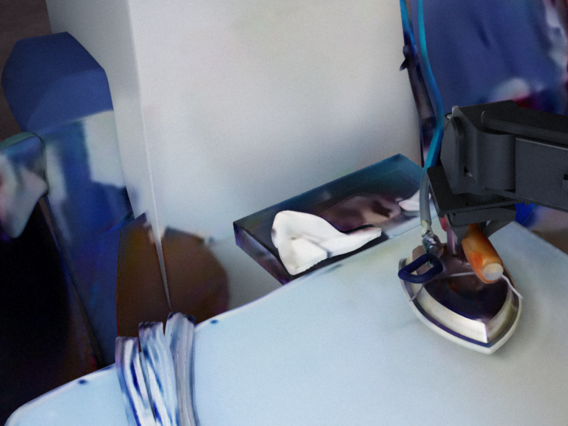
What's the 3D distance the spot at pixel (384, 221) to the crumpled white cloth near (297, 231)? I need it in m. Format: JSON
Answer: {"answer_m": 0.13}
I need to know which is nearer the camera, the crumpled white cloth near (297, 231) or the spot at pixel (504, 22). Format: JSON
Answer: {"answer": "crumpled white cloth near (297, 231)"}
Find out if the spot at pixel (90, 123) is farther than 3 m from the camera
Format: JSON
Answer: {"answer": false}
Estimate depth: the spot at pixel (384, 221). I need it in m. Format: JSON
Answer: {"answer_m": 1.35}
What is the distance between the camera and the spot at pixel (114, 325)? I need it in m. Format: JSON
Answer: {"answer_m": 1.96}
